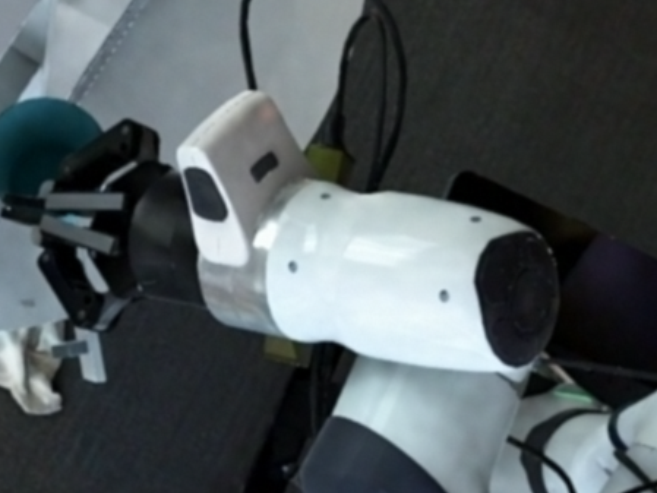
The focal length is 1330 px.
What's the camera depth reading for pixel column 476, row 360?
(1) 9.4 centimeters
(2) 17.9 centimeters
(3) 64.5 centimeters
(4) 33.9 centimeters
(3) 64.5 centimeters

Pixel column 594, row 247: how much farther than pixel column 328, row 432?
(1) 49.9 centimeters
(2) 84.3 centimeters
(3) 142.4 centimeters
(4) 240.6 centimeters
(2) 84.3 centimeters

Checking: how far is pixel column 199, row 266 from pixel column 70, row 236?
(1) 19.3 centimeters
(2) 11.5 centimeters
(2) 11.5 centimeters

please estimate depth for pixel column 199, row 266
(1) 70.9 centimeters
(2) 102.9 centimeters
(1) 70.9 centimeters

